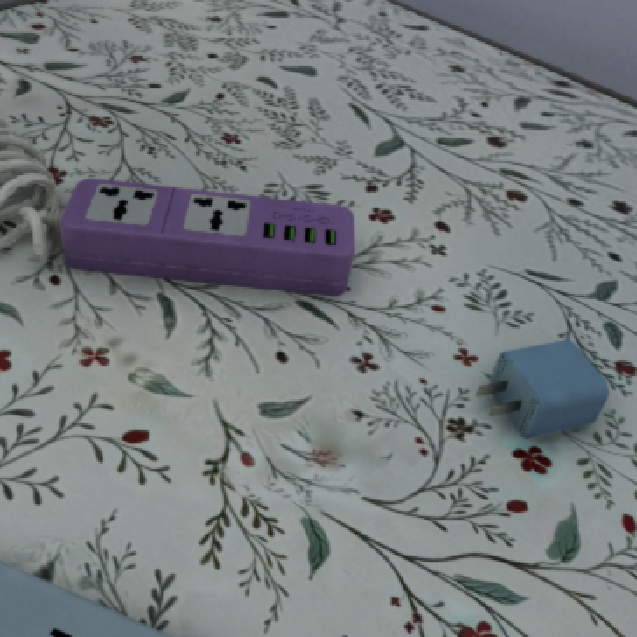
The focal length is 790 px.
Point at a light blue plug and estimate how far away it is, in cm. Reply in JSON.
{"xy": [525, 384], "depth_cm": 36.3}
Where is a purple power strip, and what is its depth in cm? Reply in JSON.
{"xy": [209, 231], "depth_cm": 41.6}
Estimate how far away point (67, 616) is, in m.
0.255
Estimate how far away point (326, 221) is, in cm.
43.7
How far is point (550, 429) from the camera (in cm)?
36.9
